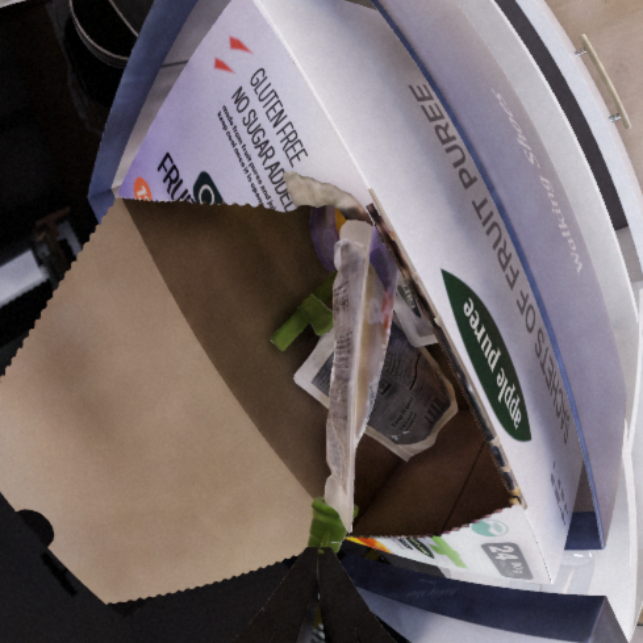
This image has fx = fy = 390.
* **depth at point (510, 489):** 4.2 inches
* **depth margin the food pouch at (368, 301) over point (455, 347):** 1.3 inches
* **dist point (616, 25) to the food pouch at (368, 301):** 29.0 inches
